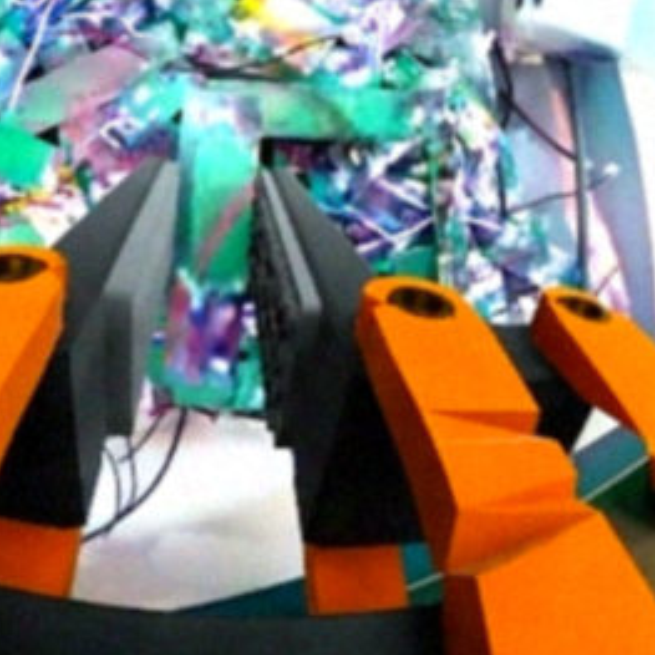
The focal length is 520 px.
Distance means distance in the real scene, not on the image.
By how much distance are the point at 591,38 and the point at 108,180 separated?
18.6cm

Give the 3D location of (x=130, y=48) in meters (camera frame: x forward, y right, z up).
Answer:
(0.136, -0.060, 0.087)

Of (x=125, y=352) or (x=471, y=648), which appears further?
(x=125, y=352)

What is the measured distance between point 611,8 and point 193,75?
0.168 metres

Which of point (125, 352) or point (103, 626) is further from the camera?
point (125, 352)

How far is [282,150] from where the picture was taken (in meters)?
0.155

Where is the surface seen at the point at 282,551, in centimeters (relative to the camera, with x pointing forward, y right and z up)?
(22.7, -1.7, -10.5)

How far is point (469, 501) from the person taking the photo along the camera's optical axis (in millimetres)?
24

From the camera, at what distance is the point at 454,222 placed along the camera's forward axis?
0.602 ft

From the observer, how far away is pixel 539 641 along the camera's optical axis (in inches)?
0.69

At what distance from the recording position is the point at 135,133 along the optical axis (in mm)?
138

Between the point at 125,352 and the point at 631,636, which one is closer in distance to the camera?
the point at 631,636

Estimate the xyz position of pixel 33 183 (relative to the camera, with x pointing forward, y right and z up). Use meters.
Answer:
(0.139, -0.092, 0.044)

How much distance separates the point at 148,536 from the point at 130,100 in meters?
0.182

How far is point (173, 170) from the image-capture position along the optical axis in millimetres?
93

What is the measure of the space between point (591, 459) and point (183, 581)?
0.219 metres

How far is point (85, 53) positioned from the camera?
13.8 centimetres

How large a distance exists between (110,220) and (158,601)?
0.744 ft

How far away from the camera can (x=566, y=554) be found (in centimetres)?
2.2

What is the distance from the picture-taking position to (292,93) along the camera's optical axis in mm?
146

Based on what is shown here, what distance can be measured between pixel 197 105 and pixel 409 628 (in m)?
0.102
